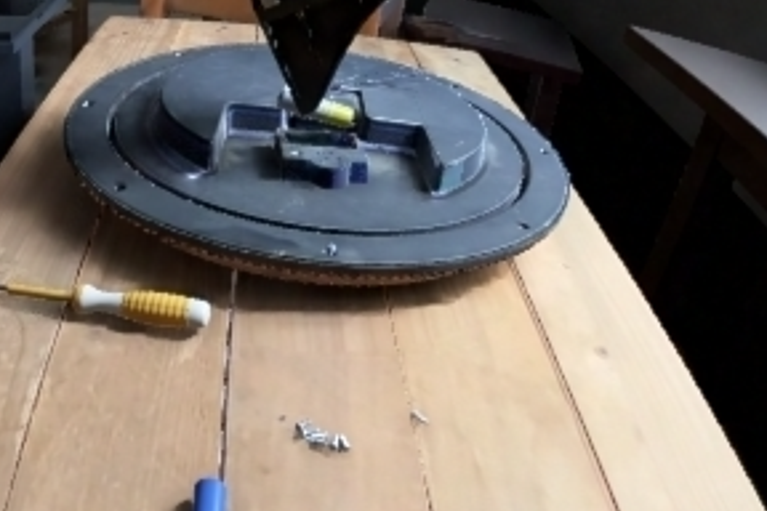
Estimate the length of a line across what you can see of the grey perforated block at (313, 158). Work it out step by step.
Real size ≈ 6.1 cm
Edge pixels: (277, 156), (370, 162)
Size in pixels = √((370 − 277)² + (162 − 156)²) = 93 px
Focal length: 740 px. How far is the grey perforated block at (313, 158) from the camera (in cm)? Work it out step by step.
Depth = focal length × real size / size in pixels = 740 × 6.1 / 93 = 48.5 cm
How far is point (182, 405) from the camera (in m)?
0.352
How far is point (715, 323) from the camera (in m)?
1.155
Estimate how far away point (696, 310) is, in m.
1.211
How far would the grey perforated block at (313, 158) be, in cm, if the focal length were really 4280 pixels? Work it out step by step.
Depth = focal length × real size / size in pixels = 4280 × 6.1 / 93 = 280.7 cm
